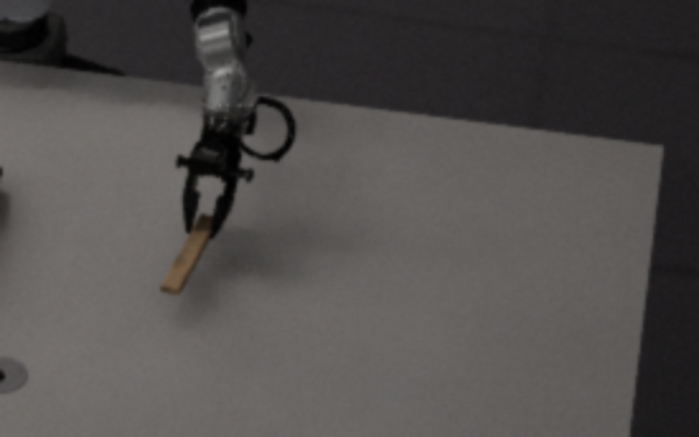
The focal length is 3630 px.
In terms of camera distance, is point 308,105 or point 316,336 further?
point 308,105

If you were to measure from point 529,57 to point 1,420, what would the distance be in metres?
1.935

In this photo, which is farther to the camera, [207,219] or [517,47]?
[517,47]

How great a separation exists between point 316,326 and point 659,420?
112.2 centimetres

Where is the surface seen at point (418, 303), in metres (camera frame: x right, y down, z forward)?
(0.081, 0.100, 4.295)

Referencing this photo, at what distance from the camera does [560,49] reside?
5867mm

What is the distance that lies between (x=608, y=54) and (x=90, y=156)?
1589 mm

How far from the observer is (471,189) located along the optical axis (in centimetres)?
445.8

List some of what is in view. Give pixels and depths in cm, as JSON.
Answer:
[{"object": "short wooden crossbar", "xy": [191, 252], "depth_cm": 427.4}]

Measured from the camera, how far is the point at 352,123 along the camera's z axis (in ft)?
14.906

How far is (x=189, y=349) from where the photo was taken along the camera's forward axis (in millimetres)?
4214

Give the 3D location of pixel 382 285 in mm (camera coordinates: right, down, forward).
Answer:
(39, 80, 4315)

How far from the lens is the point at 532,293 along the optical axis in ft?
14.171

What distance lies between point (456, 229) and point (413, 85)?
1407mm

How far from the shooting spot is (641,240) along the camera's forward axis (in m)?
4.403

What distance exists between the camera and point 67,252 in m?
4.330

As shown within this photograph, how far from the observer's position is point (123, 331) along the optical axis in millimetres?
4231
